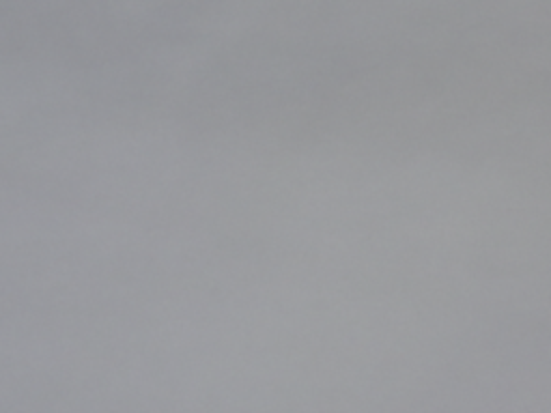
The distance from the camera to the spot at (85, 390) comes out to 33.3 centimeters.
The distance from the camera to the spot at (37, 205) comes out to 37.9 centimeters.
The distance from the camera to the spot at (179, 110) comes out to 40.1 centimeters.
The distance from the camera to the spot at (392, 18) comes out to 42.2 centimeters.
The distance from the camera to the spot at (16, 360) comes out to 34.1 centimeters.
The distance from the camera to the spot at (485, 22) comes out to 41.7 centimeters.
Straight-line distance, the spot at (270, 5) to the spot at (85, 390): 11.5 centimeters.
